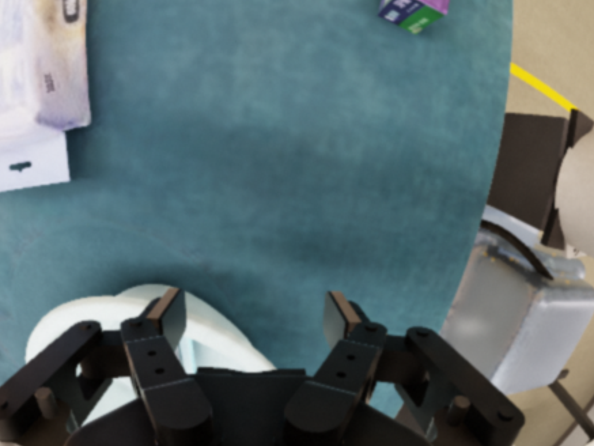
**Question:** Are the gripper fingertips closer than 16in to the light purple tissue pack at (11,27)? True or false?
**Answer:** True.

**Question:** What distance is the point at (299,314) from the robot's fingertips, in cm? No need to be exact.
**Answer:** Roughly 16cm.

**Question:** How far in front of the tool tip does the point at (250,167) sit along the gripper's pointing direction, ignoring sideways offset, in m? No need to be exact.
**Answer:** 0.12m or so.

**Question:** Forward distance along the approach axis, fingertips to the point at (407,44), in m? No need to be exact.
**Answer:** Looks like 0.10m.

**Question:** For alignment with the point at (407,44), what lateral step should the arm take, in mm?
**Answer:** Roughly 125mm to the right.

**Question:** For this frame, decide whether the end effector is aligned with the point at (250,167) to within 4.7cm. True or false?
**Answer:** False.

